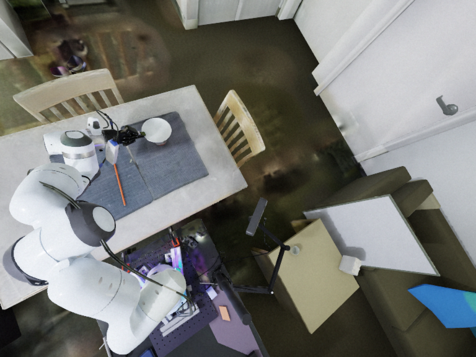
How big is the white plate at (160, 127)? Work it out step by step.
True span ≈ 14.2 cm
Opposite edges: (141, 130), (171, 130)
Span in pixels = 171 − 141 = 30 px
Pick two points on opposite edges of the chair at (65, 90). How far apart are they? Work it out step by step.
True span ≈ 21.2 cm
Opposite edges: (62, 77), (72, 115)
Span in pixels = √((72 − 62)² + (115 − 77)²) = 39 px
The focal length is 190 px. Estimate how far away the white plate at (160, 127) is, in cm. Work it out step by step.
Distance = focal length × true span / span in pixels = 190 × 14.2 / 30 = 89.9 cm
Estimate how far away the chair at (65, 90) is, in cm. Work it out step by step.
Distance = focal length × true span / span in pixels = 190 × 21.2 / 39 = 103.3 cm
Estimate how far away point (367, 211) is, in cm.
146.9
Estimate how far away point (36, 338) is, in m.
1.334
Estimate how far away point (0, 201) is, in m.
0.866
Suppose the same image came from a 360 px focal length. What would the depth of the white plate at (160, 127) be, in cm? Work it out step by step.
Distance = focal length × true span / span in pixels = 360 × 14.2 / 30 = 170.4 cm
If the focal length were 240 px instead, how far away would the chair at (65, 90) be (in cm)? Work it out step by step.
Distance = focal length × true span / span in pixels = 240 × 21.2 / 39 = 130.5 cm
